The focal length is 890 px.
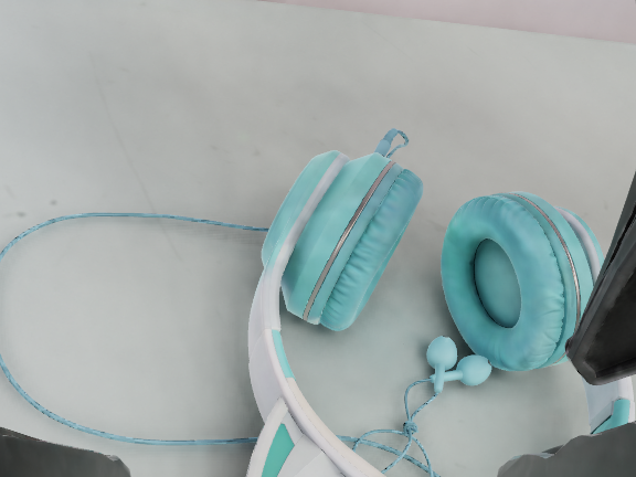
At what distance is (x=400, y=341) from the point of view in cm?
43.7

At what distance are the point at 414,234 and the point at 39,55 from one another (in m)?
0.248

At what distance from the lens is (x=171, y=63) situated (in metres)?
0.572

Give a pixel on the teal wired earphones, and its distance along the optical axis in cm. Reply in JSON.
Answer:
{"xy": [446, 348], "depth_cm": 42.5}

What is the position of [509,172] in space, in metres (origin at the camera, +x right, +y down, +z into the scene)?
(0.130, -0.045, 0.602)

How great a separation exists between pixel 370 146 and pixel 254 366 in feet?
0.799

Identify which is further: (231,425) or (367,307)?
(367,307)

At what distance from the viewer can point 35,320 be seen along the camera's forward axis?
375mm

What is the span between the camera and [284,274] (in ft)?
1.301

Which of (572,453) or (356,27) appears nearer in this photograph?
(572,453)

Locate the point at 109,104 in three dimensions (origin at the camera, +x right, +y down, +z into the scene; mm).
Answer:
(-121, -78, 515)

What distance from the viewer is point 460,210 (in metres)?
0.441

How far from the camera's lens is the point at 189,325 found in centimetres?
40.1

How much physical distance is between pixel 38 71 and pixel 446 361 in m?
0.290

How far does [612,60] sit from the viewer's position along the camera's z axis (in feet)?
2.720

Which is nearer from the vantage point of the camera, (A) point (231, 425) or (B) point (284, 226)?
(A) point (231, 425)

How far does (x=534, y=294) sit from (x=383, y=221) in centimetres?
7.8

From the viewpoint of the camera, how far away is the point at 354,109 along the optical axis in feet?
1.972
